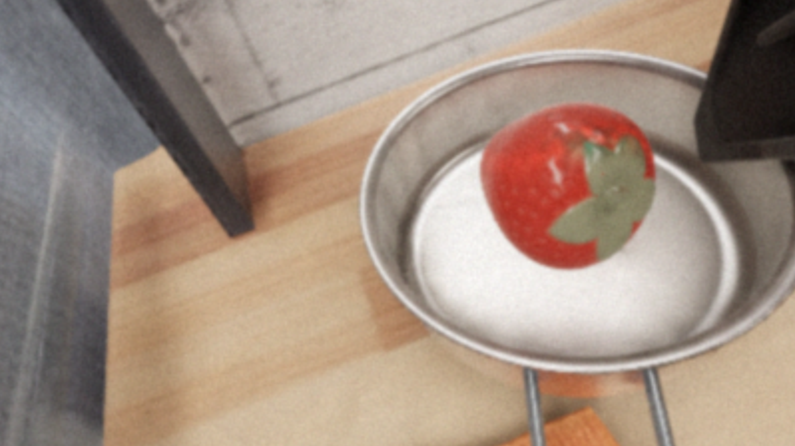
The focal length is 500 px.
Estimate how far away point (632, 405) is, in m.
0.129
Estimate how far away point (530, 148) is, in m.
0.112
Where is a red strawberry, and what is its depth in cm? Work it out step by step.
Location: (590, 198)
Endpoints: (494, 219), (651, 148)
Span in pixels = √((651 − 494)² + (219 − 148)²) = 172 px
Real span ≈ 3.8 cm
Depth = focal length × real span ÷ span in pixels = 500 × 3.8 ÷ 172 = 11.0 cm
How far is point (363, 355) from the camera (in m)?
0.152
